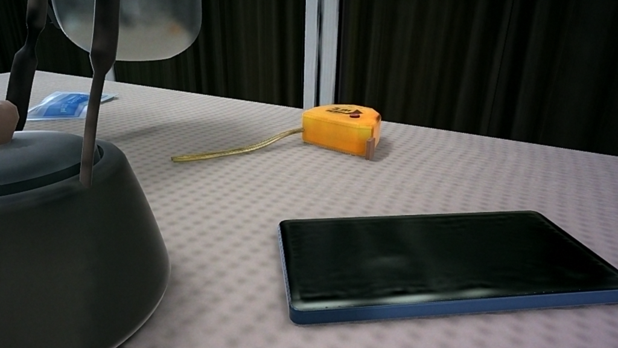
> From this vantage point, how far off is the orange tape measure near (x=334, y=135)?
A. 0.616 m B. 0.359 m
B. 0.359 m
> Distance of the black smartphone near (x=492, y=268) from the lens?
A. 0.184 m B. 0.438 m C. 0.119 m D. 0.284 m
A. 0.184 m
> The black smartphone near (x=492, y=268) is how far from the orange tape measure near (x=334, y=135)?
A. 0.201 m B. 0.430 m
A. 0.201 m
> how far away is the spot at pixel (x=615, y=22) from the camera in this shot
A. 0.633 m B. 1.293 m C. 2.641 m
A. 0.633 m
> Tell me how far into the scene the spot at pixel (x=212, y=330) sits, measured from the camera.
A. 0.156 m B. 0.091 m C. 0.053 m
A. 0.156 m
